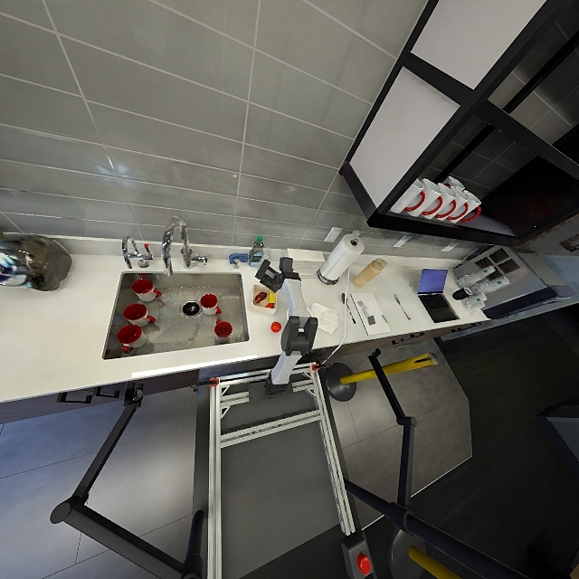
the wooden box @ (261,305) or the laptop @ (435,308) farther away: the laptop
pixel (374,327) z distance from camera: 122.8 cm
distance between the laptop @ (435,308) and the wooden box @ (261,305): 142.3 cm
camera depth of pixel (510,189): 107.3 cm
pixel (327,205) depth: 95.9 cm
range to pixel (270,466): 74.6 cm
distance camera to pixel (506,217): 109.3 cm
